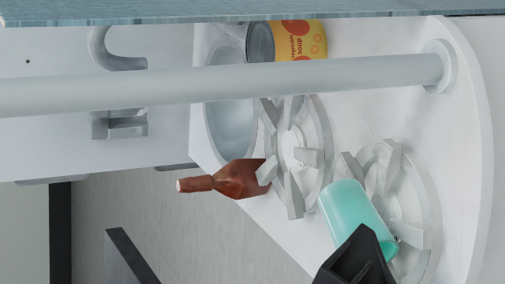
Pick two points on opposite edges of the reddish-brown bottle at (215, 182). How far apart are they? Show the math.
Actual size ≈ 8.4 cm
Edges: (176, 190), (255, 175)
Size in the image = sqrt((255 - 176)^2 + (190 - 175)^2) = 80 px
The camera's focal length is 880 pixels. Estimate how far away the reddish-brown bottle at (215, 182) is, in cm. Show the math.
Distance from the camera = focal length * actual size / size in the image = 880 * 8.4 / 80 = 92.4 cm
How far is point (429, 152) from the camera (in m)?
0.68
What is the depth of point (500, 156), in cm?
74.0
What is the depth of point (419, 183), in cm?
68.2
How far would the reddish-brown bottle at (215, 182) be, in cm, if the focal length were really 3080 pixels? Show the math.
Distance from the camera = focal length * actual size / size in the image = 3080 * 8.4 / 80 = 323.4 cm
